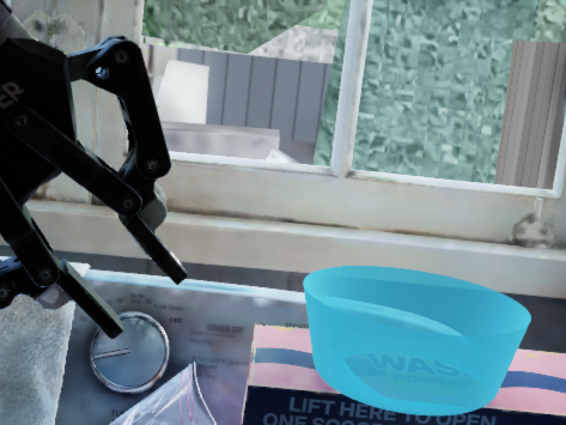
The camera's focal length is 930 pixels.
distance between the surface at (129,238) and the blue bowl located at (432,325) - 0.55 meters.
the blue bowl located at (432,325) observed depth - 0.54 meters.
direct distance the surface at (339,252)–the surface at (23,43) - 0.71 meters.
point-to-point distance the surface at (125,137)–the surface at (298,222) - 0.22 meters.
